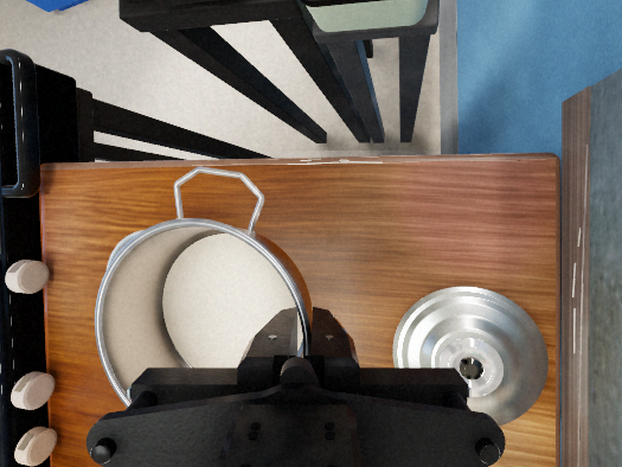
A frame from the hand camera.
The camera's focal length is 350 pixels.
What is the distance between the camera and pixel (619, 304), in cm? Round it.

about 16 centimetres

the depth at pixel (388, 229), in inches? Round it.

about 9 inches

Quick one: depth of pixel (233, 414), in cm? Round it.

about 9 centimetres

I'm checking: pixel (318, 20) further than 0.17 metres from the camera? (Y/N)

Y

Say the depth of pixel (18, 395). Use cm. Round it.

about 29 centimetres

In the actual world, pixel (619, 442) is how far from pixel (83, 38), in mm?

about 1447 millimetres

